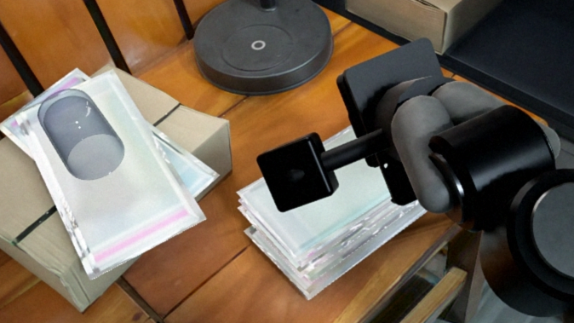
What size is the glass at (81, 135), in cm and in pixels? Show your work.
Physical size: about 7.6 cm
Opposite edges: (53, 93), (107, 174)
Size in pixels = sqrt((107 - 53)^2 + (174 - 93)^2) = 97 px
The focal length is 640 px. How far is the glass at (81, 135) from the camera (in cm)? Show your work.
Distance = focal length * physical size / size in pixels = 640 * 7.6 / 97 = 50.1 cm
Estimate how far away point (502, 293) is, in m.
0.32
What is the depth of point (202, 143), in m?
0.58
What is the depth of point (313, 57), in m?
0.72
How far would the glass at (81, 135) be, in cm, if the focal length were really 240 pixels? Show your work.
Distance = focal length * physical size / size in pixels = 240 * 7.6 / 97 = 18.8 cm
